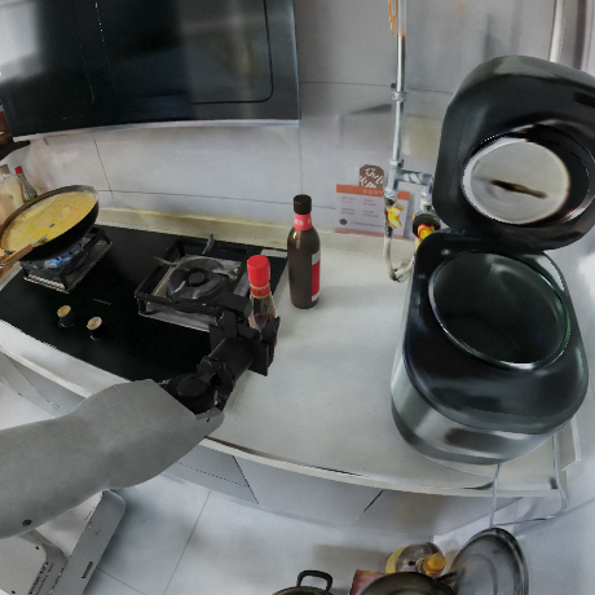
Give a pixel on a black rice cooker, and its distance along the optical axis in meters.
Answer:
(542, 133), 0.329 meters

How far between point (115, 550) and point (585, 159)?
161.2 centimetres

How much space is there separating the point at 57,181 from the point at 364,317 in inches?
42.05

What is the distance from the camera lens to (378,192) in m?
0.766

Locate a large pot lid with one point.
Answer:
[485,569]

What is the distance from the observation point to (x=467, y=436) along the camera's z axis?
38.5 centimetres

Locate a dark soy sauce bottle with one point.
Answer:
(308, 290)

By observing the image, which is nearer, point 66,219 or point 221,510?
point 66,219

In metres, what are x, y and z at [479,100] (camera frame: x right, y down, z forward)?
(0.218, -0.219, 0.337)

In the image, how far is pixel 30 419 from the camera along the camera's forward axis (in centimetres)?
130.1

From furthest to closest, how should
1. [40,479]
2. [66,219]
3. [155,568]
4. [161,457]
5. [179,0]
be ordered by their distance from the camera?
1. [155,568]
2. [66,219]
3. [179,0]
4. [161,457]
5. [40,479]

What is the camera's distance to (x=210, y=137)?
76.4cm

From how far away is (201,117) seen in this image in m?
0.624

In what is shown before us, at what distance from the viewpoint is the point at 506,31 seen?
1.480 feet

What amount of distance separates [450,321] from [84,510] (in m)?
1.163

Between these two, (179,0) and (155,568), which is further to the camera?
(155,568)

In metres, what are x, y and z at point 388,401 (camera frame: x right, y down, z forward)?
(0.161, 0.184, 0.604)

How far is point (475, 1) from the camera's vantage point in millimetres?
430

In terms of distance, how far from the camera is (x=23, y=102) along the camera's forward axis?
65.8cm

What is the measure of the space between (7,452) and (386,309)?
27.39 inches
